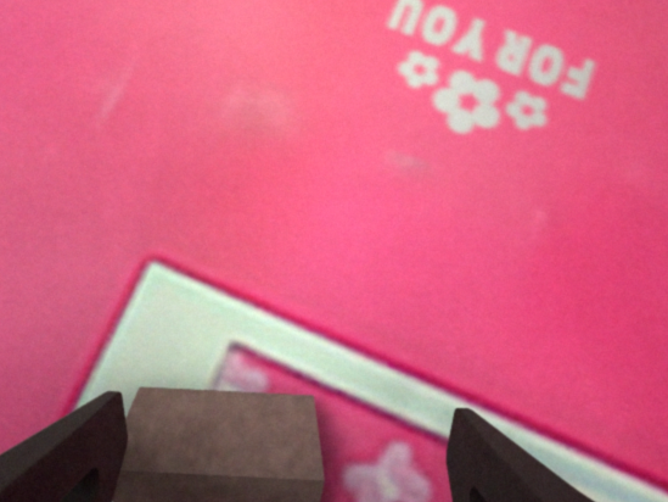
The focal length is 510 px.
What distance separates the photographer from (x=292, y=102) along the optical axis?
0.479 feet

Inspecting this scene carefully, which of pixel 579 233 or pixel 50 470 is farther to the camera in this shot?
pixel 579 233

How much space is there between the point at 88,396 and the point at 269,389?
0.046 m

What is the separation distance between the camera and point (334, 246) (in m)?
0.138

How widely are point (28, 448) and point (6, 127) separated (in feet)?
0.331

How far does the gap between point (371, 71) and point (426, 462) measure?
0.106 metres

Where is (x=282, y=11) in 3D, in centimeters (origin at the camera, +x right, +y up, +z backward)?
(-1.5, 7.1, -15.2)

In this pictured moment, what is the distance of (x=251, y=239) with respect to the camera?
0.448ft

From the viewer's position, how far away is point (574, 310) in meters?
0.141

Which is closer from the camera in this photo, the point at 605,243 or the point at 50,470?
the point at 50,470

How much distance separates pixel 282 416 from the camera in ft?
0.401

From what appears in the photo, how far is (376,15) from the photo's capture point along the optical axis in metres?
0.154

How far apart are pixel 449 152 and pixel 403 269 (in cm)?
3.6

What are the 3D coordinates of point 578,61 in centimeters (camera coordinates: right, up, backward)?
(7.1, 5.5, -15.7)

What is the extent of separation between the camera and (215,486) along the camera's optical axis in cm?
11.2

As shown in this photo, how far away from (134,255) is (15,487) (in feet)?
0.245

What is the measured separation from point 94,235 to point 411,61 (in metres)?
0.102

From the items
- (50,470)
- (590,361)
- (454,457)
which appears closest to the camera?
(50,470)

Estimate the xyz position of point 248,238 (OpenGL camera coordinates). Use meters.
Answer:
(-0.023, 0.003, -0.137)

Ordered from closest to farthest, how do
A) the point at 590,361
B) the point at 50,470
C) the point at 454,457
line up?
the point at 50,470
the point at 454,457
the point at 590,361

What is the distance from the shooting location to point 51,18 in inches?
5.69

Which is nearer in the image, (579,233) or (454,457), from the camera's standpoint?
(454,457)

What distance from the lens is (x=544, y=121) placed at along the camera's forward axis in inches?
5.97
